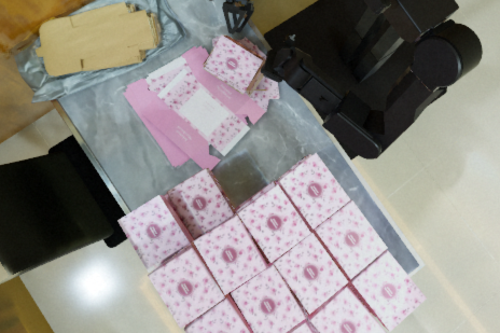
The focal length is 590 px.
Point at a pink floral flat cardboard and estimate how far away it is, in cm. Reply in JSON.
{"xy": [200, 125], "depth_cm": 176.9}
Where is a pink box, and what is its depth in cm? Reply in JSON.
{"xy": [275, 307], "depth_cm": 137.0}
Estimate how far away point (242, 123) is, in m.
1.787
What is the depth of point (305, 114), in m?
1.831
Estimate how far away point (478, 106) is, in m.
2.688
